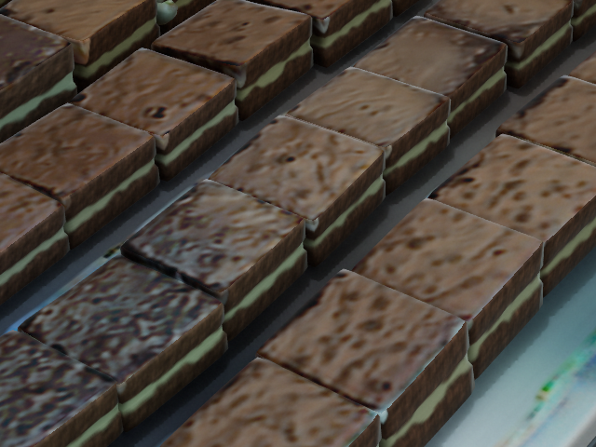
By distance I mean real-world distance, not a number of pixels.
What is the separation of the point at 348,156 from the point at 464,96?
0.080 m

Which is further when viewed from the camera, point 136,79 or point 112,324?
point 136,79

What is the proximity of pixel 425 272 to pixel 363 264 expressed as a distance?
0.025 meters

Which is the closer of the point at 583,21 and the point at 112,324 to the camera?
the point at 112,324

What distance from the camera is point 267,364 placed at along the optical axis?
562 millimetres

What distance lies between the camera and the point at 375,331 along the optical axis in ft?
1.872

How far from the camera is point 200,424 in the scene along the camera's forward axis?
1.770ft

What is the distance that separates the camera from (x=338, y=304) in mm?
585

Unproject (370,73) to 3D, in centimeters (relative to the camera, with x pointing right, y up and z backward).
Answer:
(3.3, 6.9, -72.2)

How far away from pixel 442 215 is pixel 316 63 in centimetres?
17.1

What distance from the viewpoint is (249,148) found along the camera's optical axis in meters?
0.672

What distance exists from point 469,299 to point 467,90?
15.9 cm

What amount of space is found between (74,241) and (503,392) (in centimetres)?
19.3

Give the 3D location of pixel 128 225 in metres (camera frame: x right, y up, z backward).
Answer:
(-0.073, -0.001, -0.675)

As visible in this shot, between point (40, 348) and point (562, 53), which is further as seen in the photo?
point (562, 53)

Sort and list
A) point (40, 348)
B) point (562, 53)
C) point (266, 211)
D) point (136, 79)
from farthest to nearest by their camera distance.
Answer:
1. point (562, 53)
2. point (136, 79)
3. point (266, 211)
4. point (40, 348)

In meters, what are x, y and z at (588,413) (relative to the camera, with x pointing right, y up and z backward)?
(0.106, -0.070, -0.578)

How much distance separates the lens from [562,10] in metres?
0.760

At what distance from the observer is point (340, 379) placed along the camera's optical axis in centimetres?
55.3

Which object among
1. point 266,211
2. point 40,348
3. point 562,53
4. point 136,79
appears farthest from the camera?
point 562,53

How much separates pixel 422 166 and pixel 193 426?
0.678 ft

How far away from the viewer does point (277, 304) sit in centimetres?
63.1

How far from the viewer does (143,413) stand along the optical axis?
0.577 metres
